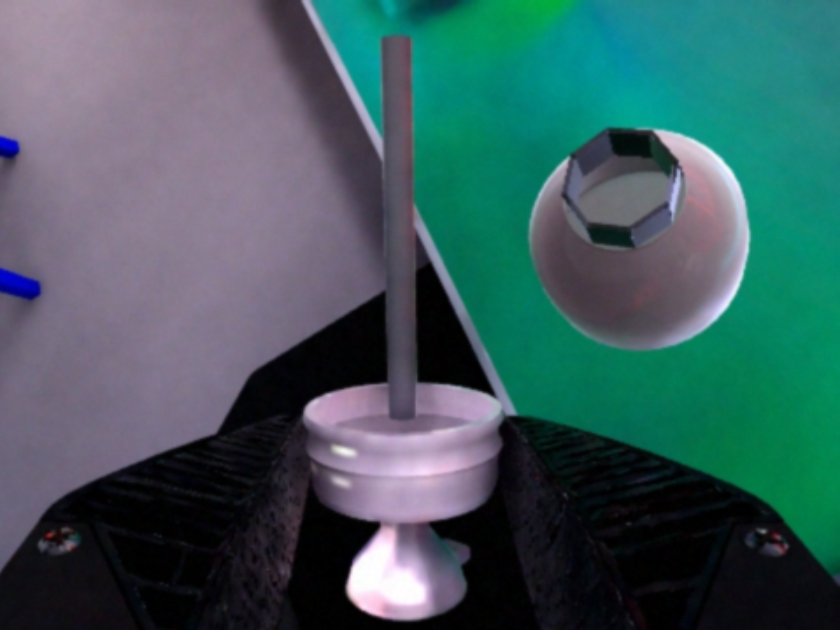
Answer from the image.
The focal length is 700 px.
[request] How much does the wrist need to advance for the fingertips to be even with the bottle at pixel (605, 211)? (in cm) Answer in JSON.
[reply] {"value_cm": 13.8}
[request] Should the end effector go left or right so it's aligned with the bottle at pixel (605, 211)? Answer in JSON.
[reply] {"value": "right"}
